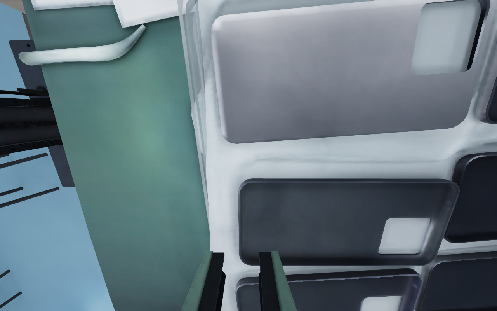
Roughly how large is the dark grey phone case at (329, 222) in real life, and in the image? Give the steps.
Real size: about 17.4 cm
Endpoints: (238, 222), (448, 222)
Size in the image = 448 - 238 = 210 px
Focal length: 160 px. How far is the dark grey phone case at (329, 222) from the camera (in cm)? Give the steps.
Distance = focal length * real size / size in the image = 160 * 17.4 / 210 = 13.3 cm
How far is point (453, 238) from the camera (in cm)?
14.2
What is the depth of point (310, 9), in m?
0.092
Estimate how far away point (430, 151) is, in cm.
11.8
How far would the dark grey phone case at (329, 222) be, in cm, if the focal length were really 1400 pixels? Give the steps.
Distance = focal length * real size / size in the image = 1400 * 17.4 / 210 = 116.0 cm
